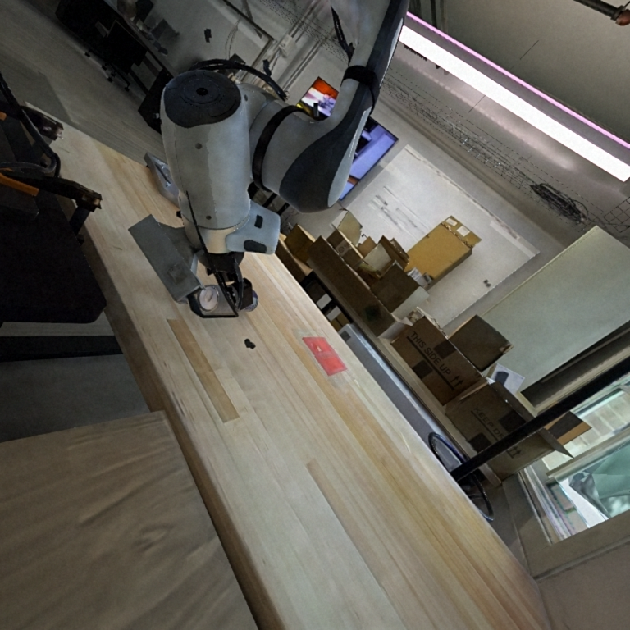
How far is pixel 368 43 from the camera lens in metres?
0.304

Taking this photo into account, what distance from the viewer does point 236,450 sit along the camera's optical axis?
37.4cm

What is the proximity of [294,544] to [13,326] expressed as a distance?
1.232 metres

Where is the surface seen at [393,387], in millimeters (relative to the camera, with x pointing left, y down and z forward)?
(-397, 368, 1463)

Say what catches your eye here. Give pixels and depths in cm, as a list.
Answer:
- open carton (363, 252): 204.2 cm
- flat red rectangle (343, 372): 83.3 cm
- wide carton (424, 355): 159.3 cm

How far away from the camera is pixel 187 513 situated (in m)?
0.292

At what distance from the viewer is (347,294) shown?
1.635 meters

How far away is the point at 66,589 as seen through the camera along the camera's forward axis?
0.202 meters

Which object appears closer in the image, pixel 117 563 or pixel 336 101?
pixel 117 563

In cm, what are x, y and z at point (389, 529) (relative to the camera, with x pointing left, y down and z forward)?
(-12.5, 36.1, 48.6)

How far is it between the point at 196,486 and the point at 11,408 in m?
0.906

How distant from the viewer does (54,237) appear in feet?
1.211

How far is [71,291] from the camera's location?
33.1 centimetres

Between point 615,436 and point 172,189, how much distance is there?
1.881 metres

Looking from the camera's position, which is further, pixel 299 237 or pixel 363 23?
pixel 299 237

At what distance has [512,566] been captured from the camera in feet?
2.429

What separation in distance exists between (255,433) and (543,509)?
1210 mm

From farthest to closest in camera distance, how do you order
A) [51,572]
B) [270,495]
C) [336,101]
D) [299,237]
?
[299,237]
[270,495]
[336,101]
[51,572]
